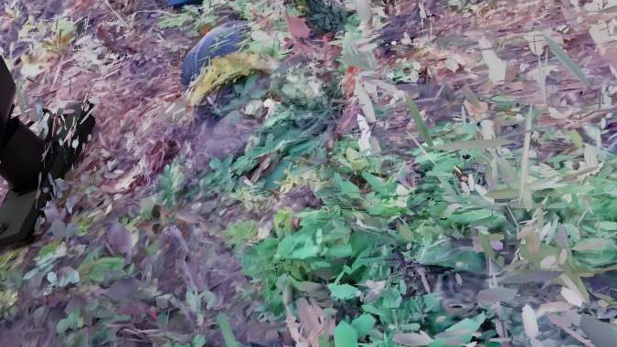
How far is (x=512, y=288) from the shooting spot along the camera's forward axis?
676 millimetres

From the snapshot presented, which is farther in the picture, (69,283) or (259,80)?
(259,80)

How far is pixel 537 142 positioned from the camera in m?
0.718

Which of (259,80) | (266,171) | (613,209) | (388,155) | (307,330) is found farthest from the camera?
(259,80)

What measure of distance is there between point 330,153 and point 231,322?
5.81 inches

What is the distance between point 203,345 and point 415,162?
0.712 feet

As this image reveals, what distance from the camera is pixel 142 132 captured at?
44.78 inches

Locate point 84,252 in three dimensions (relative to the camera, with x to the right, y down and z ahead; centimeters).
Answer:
(-22.1, 7.8, 99.5)

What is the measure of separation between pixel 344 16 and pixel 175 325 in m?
0.358

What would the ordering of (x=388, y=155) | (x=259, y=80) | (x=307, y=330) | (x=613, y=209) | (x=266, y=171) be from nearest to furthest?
(x=613, y=209), (x=307, y=330), (x=388, y=155), (x=266, y=171), (x=259, y=80)

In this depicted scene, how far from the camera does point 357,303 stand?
73.8 cm

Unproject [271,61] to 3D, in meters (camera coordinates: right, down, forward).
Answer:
(-0.038, -0.113, 1.030)

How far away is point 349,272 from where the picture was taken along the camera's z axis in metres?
0.738

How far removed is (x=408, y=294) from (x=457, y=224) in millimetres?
60

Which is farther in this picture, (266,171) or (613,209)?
(266,171)

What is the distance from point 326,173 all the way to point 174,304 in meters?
0.165

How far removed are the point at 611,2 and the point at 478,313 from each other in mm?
235

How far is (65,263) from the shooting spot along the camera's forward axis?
3.260ft

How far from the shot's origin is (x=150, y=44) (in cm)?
130.0

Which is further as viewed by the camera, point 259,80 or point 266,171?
point 259,80

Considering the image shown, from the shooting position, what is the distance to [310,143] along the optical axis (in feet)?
3.009

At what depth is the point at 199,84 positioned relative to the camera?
106.5 centimetres

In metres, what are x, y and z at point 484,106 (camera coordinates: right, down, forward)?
(0.120, -0.046, 0.702)
